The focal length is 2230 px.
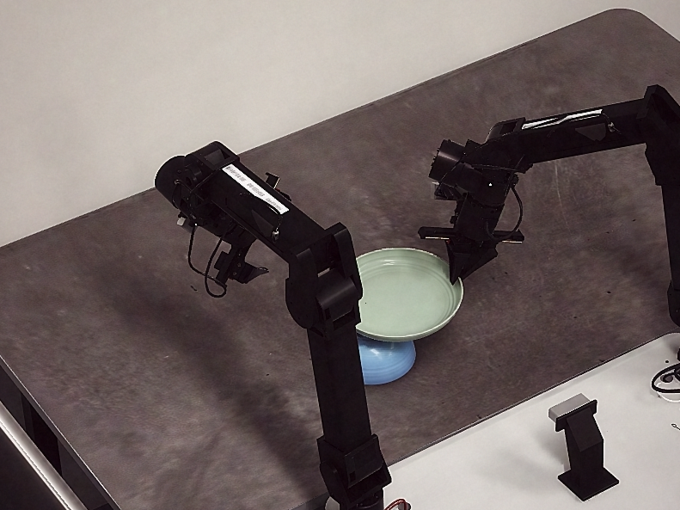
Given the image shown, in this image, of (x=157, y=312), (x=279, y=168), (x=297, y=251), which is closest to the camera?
(x=297, y=251)

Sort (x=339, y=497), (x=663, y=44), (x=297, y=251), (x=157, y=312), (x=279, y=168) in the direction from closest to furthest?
1. (x=297, y=251)
2. (x=339, y=497)
3. (x=157, y=312)
4. (x=279, y=168)
5. (x=663, y=44)

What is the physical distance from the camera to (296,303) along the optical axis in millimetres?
2890

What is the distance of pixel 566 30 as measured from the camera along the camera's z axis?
4.062 meters

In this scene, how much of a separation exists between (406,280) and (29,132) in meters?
0.645

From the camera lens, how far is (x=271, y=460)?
10.567 feet

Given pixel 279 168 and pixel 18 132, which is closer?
pixel 18 132

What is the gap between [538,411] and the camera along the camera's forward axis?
328.0cm

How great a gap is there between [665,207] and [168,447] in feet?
2.608

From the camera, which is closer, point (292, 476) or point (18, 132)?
point (292, 476)

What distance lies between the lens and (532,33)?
13.246 feet

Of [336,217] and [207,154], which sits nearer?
[207,154]

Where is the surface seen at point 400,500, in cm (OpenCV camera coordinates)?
(8.4, 34.3, 313.0)

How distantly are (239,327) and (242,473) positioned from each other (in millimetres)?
318

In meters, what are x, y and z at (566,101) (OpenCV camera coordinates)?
(0.394, -0.267, 3.891)

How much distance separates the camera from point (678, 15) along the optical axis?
423.6 cm

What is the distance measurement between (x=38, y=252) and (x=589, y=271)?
88.3 centimetres

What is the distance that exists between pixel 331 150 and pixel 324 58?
6.15 inches

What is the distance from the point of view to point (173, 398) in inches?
130.93

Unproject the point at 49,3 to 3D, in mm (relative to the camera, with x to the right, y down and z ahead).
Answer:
(-442, -384, 3406)

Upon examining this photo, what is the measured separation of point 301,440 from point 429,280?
33.4cm

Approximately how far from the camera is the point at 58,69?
348.6cm

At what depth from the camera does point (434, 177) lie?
3274 millimetres
